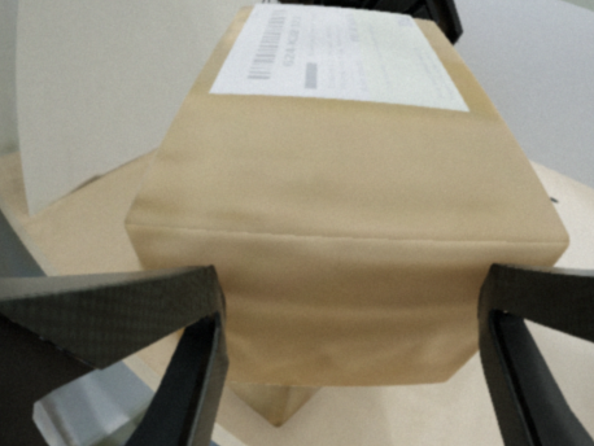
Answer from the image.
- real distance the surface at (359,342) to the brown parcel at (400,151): 5 cm
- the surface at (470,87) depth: 11 cm
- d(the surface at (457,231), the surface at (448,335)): 4 cm
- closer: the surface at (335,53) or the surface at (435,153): The surface at (435,153)
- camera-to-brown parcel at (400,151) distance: 9 cm
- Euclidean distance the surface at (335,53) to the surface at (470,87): 5 cm
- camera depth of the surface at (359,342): 10 cm
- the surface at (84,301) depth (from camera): 3 cm
